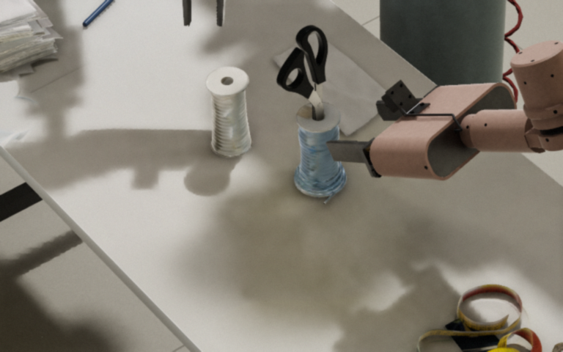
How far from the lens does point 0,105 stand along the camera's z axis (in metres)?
2.695

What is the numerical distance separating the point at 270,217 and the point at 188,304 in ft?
0.556

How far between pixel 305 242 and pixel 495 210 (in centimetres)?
23.4

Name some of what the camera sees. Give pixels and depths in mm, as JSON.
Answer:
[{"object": "black handled scissors", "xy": [317, 76], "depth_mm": 2450}, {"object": "blue pen", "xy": [97, 11], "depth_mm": 2814}, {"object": "blue ribbon spool", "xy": [312, 175], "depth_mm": 2540}, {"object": "white ribbon spool", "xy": [224, 141], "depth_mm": 2596}, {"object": "measuring tape", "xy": [491, 329], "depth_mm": 2384}]

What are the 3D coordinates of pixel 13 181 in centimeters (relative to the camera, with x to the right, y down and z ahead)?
(-47.0, 1.0, 366.4)

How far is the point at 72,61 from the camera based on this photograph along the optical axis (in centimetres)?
275.2

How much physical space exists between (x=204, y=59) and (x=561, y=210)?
1.734 ft

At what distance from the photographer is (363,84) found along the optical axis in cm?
269.4

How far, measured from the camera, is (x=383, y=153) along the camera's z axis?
2320mm

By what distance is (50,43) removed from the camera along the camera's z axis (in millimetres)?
2756

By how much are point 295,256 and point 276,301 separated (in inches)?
2.95

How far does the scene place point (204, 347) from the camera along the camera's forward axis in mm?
2384

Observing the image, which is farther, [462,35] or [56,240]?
[56,240]

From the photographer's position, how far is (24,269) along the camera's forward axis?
11.513 ft

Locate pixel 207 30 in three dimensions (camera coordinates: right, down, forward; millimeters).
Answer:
(-98, -194, 2789)

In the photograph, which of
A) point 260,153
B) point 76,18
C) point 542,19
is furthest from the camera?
point 542,19

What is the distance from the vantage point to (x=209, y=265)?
2.476 m

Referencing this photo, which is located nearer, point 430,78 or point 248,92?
point 248,92
